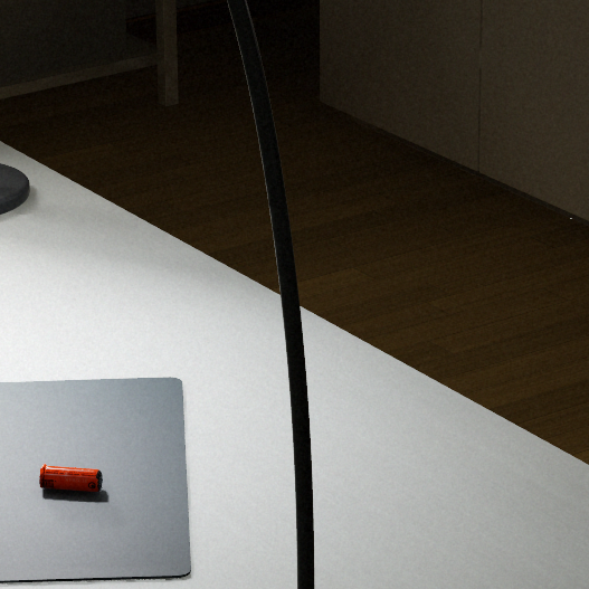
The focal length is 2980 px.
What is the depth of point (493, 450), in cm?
260.4
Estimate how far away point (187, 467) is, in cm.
258.9
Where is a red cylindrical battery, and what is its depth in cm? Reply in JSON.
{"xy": [51, 477], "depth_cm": 253.9}
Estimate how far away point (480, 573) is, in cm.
239.6
